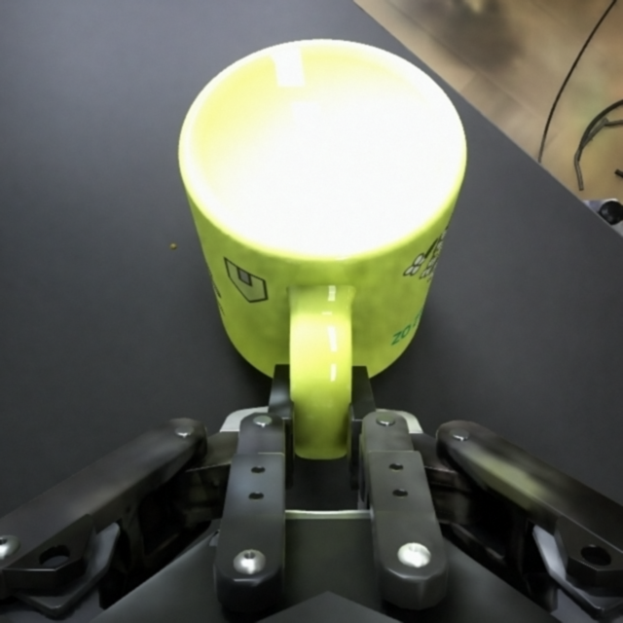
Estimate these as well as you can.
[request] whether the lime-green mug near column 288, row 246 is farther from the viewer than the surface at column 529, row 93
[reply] no
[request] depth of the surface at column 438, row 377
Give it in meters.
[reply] 0.272 meters
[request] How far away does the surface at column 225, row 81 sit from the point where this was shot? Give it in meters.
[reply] 0.192 meters
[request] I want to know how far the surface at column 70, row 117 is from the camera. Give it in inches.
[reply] 11.6 inches
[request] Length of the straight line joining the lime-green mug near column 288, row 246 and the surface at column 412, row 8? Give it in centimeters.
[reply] 116.3 centimeters
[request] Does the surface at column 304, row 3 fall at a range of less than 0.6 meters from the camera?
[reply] yes
